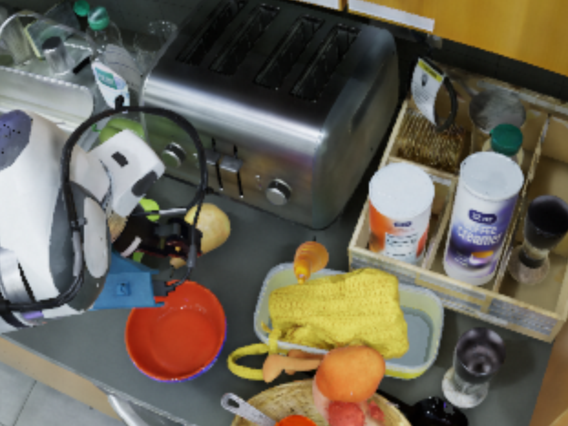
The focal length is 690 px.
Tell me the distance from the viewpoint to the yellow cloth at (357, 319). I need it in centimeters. The depth is 85.2 centimetres.
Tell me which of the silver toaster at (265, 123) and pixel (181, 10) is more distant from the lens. Pixel (181, 10) is the farther one.
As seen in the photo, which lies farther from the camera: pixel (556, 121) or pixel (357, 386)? Farther: pixel (556, 121)
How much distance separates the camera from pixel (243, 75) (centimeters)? 89.9 centimetres, roughly.
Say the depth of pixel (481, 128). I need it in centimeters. That's 92.1 centimetres.
